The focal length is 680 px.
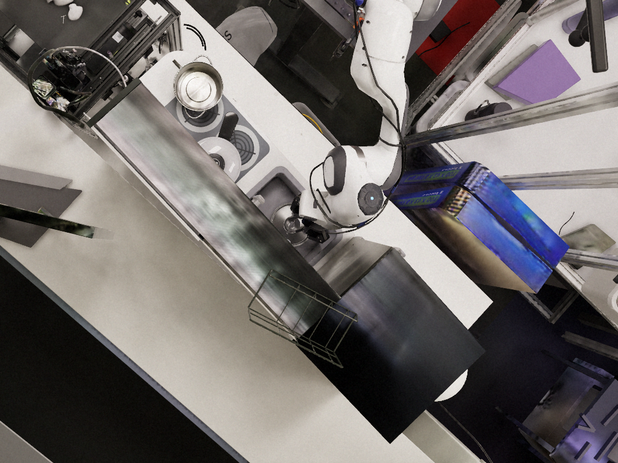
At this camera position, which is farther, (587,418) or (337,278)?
(587,418)

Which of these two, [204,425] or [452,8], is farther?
[452,8]

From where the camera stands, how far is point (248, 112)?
2227mm

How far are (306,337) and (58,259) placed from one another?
719 mm

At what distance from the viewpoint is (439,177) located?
2429 millimetres

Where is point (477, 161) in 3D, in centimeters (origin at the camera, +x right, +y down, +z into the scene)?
(61.7, -25.8, 250.5)

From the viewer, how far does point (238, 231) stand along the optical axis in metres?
1.353

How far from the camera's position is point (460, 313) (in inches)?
93.91

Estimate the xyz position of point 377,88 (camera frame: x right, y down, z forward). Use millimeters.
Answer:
(142, -297, 1416)

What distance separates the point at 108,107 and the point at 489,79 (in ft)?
5.209

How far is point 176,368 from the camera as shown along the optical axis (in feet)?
5.776

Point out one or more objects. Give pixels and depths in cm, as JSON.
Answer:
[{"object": "grey angular panel", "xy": [3, 202], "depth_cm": 166.3}, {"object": "lilac box", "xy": [545, 64], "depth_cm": 243.7}, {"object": "silver metal pan", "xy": [197, 76], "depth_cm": 168.3}, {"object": "wire basket", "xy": [315, 299], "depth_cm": 132.7}, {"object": "black box", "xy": [402, 344], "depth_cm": 142.0}]

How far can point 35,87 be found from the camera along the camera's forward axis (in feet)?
5.247

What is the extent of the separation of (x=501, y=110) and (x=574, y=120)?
1.512 feet

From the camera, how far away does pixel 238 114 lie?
5.596 feet

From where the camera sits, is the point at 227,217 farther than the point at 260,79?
No

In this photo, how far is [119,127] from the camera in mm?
1302

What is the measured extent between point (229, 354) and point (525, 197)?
1.344 meters
